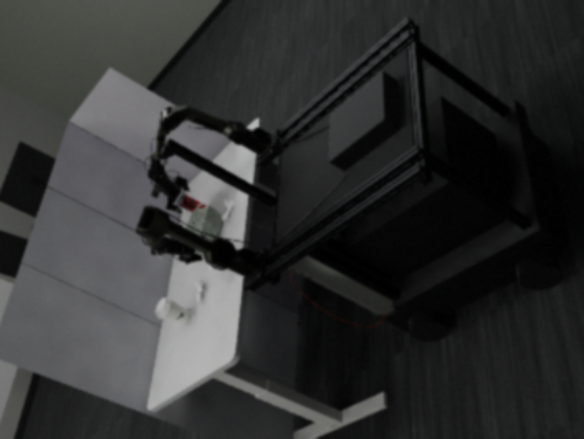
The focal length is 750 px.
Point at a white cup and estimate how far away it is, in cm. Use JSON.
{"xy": [166, 306], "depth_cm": 290.6}
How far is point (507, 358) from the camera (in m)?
2.526
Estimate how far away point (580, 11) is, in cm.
298.6
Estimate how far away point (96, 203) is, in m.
3.295
